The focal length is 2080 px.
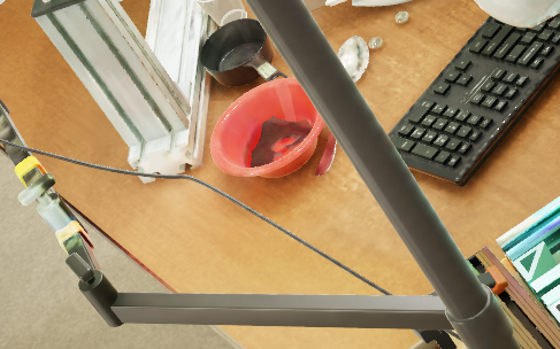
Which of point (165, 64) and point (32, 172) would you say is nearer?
point (32, 172)

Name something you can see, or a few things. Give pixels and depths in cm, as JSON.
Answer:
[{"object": "red bowl", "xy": [291, 122], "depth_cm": 241.0}, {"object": "black measuring cup", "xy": [234, 53], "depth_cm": 255.4}]

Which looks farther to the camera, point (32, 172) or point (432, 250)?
point (32, 172)

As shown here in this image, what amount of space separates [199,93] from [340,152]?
0.241m

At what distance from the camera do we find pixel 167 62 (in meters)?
2.534

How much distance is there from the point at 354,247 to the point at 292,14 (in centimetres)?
81.9

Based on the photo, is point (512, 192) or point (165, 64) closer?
point (512, 192)

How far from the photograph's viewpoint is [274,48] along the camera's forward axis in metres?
2.529

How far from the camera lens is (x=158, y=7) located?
2.618m

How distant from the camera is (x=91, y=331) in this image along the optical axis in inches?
139.32

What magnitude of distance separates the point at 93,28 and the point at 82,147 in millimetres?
281

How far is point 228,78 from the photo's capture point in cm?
249.7

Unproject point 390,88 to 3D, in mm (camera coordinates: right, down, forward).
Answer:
(126, -98, 2385)

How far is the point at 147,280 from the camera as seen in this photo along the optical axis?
11.681 ft

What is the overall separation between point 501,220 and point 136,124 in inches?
19.20

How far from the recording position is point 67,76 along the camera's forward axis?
2.684 metres

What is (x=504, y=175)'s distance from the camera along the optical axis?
2211mm

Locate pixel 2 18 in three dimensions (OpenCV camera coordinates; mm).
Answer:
(-378, -212, 2839)
